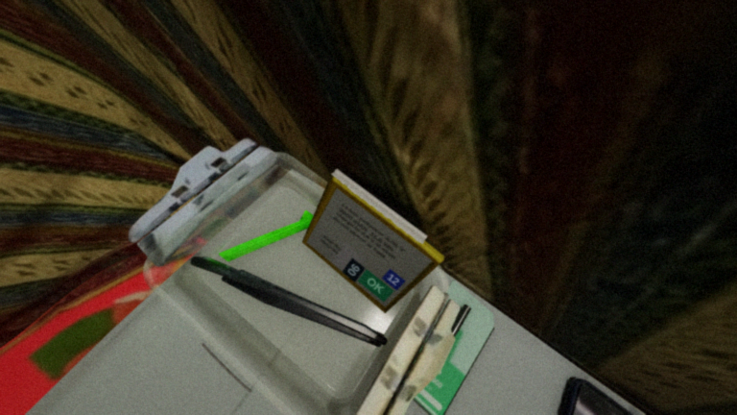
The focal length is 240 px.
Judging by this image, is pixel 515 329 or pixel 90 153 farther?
pixel 90 153

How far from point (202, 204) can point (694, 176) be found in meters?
0.218

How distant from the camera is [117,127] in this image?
26.1 centimetres

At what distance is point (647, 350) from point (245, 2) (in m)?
0.255

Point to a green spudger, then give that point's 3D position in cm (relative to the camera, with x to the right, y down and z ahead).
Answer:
(290, 231), at (-6.4, 1.9, 19.5)

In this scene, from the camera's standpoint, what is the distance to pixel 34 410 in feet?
0.469

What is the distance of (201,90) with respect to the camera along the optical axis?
19.3cm

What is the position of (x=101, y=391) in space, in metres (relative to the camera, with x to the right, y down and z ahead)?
(-0.168, 0.116, 0.149)

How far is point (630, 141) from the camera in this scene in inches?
2.45

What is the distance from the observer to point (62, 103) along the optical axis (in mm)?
221

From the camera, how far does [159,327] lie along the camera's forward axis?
0.165m

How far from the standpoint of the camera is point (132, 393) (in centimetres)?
15.0

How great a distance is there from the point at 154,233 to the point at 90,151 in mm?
215

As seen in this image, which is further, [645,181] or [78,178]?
[78,178]

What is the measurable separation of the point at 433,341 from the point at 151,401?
0.592 feet

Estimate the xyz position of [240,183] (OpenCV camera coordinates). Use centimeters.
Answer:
(-9.2, -1.7, 17.1)

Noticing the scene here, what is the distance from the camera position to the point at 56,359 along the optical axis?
0.297 m

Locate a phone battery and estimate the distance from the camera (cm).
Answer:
(403, 256), 15.6 cm

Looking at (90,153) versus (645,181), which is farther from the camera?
(90,153)
